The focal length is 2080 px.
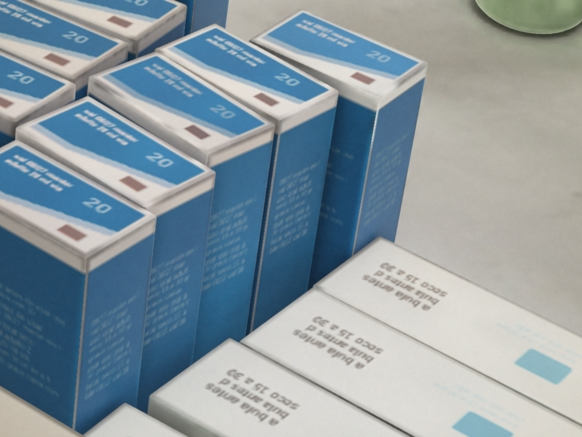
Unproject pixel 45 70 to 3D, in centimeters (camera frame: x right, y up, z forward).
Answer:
(-6.3, 3.8, 53.1)

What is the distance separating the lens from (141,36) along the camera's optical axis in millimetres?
550

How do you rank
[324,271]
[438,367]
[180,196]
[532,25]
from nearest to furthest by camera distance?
[180,196]
[438,367]
[324,271]
[532,25]

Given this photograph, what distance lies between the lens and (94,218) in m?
0.476

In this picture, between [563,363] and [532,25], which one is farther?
[532,25]

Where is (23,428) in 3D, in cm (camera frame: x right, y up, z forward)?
(-5.5, -4.3, 42.5)

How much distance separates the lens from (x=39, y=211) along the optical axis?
47.6 centimetres

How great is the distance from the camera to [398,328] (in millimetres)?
541

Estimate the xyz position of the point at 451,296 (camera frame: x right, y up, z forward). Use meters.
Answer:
(0.043, -0.021, 0.556)

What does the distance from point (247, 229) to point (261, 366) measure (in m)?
0.037

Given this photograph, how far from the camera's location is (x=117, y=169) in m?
0.495

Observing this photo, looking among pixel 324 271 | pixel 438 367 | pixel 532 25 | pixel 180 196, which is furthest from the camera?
pixel 532 25

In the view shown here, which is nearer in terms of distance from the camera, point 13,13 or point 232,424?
point 232,424

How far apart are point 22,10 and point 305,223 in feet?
0.309

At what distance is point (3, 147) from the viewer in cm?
49.6

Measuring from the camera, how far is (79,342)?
47.7 centimetres

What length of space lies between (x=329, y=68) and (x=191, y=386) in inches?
3.76

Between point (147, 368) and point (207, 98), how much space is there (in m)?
0.070

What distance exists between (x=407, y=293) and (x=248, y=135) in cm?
7.1

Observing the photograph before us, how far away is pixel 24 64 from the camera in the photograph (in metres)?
0.531

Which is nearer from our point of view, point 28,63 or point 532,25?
point 28,63

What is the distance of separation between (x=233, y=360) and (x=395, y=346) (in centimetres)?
4.4

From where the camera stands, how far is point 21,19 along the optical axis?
1.801ft
